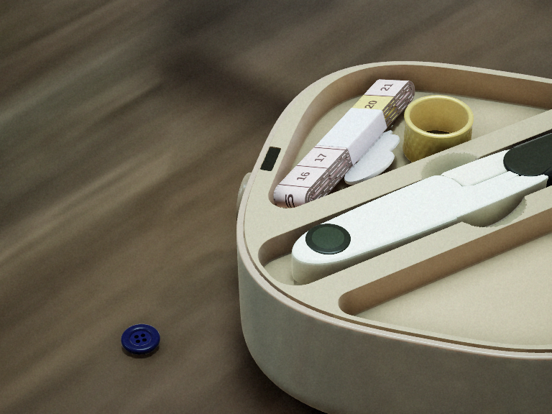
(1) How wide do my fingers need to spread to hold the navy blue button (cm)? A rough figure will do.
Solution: ~1 cm
